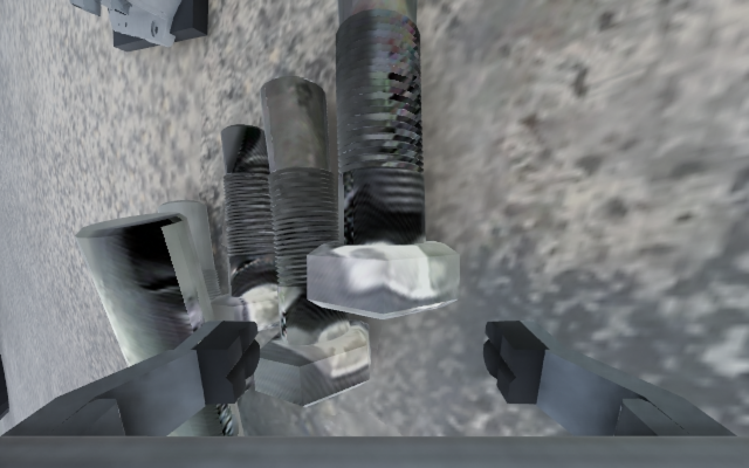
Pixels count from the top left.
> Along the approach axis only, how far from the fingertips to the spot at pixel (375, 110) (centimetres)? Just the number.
5
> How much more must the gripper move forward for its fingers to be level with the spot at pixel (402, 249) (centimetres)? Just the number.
3
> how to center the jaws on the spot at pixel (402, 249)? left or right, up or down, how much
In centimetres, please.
1 to the right, 2 up
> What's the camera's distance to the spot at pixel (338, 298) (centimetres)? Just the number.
11
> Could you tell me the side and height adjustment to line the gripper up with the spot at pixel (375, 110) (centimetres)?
0 to the right, 9 up
